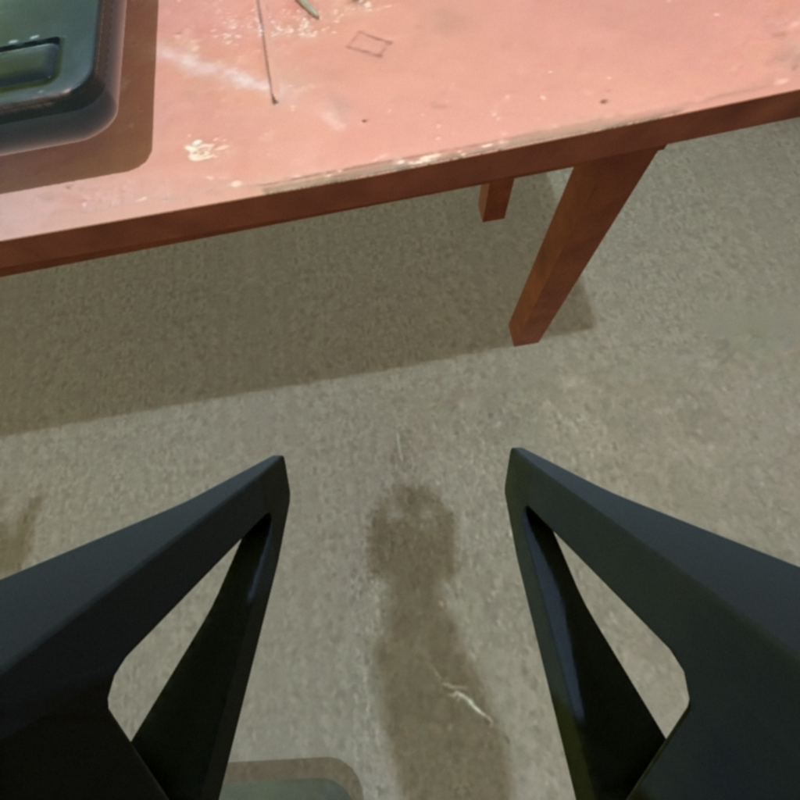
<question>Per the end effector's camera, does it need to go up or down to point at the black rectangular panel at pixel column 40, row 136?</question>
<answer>up</answer>
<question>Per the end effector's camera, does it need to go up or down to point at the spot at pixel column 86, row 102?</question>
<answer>up</answer>
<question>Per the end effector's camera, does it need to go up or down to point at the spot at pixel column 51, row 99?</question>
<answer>up</answer>
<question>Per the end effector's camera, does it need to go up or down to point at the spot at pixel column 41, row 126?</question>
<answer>up</answer>
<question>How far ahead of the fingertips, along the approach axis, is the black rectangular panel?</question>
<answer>18.7 centimetres</answer>
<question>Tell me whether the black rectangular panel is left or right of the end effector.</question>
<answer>left</answer>
